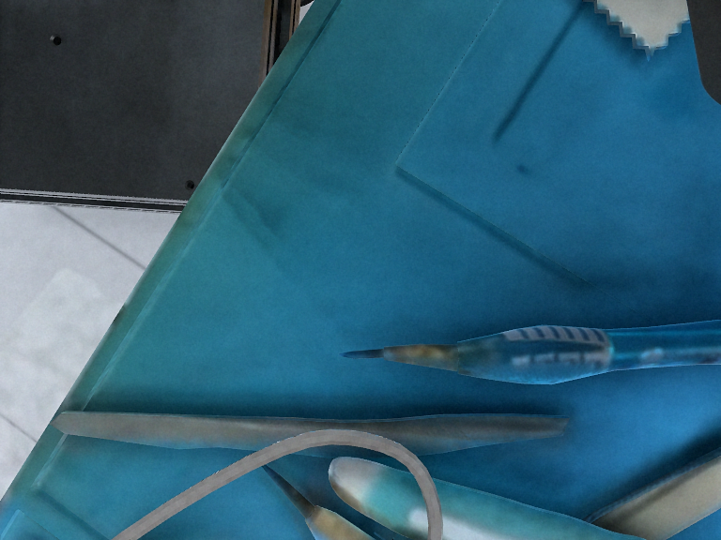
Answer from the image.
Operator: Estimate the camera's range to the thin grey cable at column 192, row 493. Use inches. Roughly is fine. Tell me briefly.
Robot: Approximately 4in.
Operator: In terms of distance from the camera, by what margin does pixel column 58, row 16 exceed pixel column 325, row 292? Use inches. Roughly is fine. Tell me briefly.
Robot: Something like 13in.
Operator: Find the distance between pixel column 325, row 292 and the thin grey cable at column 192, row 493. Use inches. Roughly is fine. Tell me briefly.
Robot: Just about 2in.
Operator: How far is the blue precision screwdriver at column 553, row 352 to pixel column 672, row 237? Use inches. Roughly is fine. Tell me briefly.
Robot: Somewhere around 2in.
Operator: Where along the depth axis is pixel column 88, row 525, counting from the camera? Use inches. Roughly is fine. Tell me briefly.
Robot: Roughly 5in.
